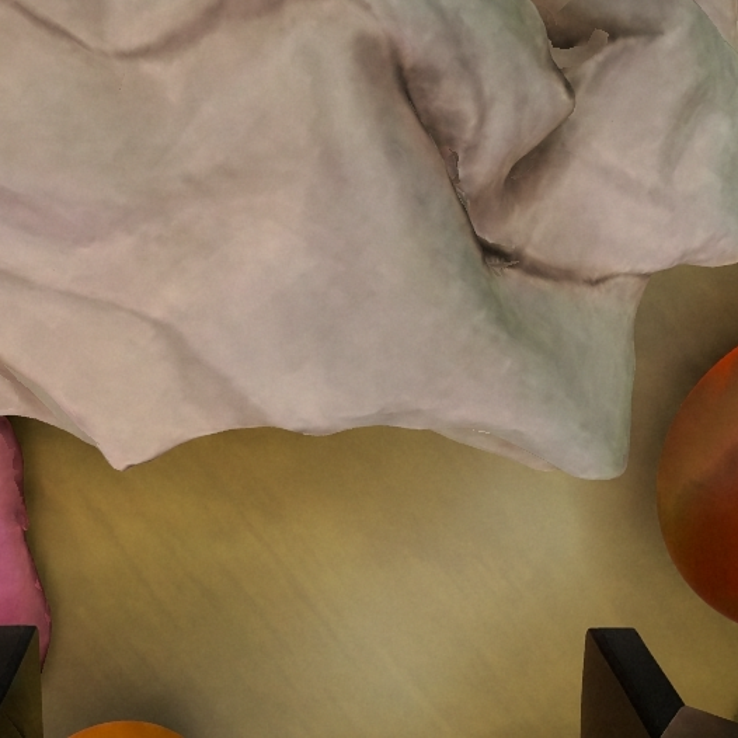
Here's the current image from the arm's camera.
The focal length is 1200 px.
Is the gripper going to be short of the point at <734, 37> even after moving 21 centimeters in the direction it points? Write 1 for yes and 0 for no. 0
How much further along its pointing direction must the tool tip go to reach the level of the point at <61, 16>? Roughly is fine. 7 centimeters
distance camera the point at <679, 594>
Roughly is fine. 34 centimeters
The point at <679, 594> sideways from the fingers: how far? Roughly is fine. right 11 centimeters
to point at the point at <61, 16> how must the gripper move in left right and up down
Roughly is fine. left 5 centimeters; up 10 centimeters
